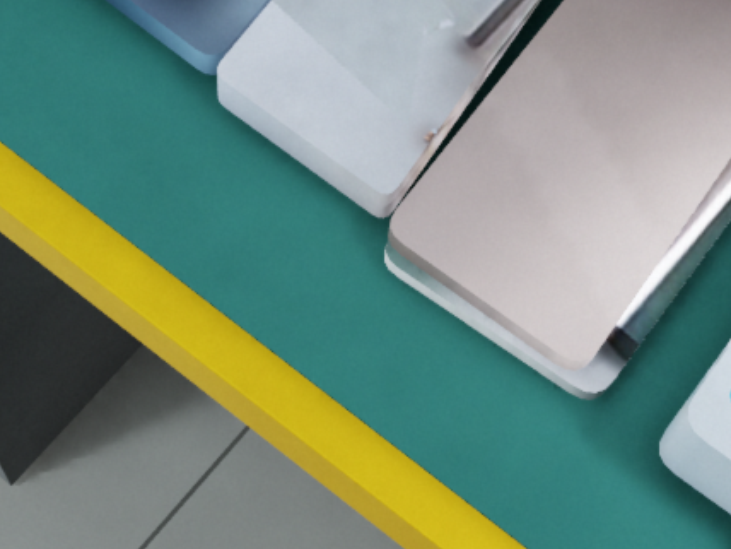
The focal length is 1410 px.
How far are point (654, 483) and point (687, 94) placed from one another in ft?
0.39

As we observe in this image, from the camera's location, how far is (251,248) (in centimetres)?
42.1

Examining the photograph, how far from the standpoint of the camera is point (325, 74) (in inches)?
16.95

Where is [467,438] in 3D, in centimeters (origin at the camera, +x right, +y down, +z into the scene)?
(2.8, 4.6, 40.0)

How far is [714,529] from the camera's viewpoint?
0.40 metres

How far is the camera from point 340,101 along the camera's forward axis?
427 millimetres

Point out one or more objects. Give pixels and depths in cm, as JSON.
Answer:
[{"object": "pinkish-beige phone", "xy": [610, 146], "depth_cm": 42.9}, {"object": "white smartphone", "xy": [376, 19], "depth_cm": 44.0}]

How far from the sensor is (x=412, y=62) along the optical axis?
1.425ft

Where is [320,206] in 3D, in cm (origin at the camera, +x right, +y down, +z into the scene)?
(-1.4, -2.1, 42.9)

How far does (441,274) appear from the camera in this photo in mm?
409

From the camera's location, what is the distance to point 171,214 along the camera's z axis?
1.391 ft

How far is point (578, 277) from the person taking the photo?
0.41 metres

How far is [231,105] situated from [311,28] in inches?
1.33
